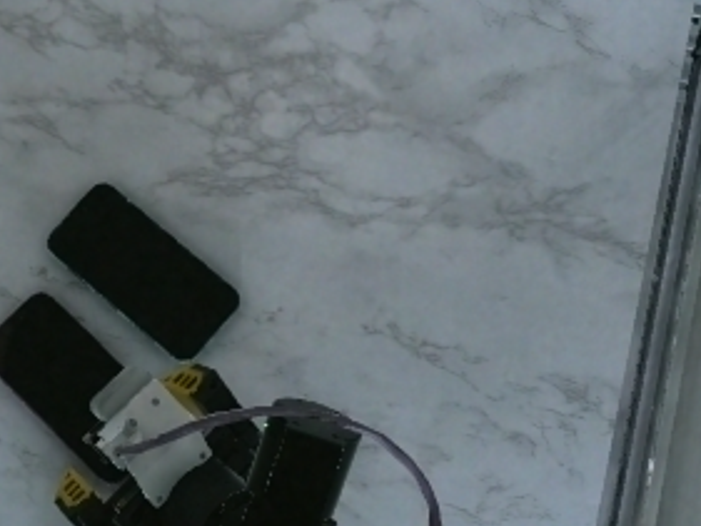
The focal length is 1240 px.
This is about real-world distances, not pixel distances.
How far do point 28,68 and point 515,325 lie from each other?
0.431 metres

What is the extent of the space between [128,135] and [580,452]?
423 millimetres

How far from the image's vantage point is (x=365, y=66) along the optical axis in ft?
3.315

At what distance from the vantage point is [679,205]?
3.489 feet

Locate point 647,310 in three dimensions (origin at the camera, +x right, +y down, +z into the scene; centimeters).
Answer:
(24.2, 4.0, 105.9)

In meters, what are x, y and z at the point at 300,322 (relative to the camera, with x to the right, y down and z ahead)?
(-0.039, 0.046, 0.950)

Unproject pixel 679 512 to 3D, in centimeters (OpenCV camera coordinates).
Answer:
(24.7, 19.0, 97.1)

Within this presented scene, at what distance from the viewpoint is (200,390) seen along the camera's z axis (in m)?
0.840

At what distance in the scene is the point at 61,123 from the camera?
3.160 ft

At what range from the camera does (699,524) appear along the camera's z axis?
929 millimetres

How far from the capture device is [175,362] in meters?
0.928

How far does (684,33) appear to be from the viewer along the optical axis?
105.6 centimetres

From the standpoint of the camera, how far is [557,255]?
992 mm

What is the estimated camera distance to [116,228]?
93.7 centimetres
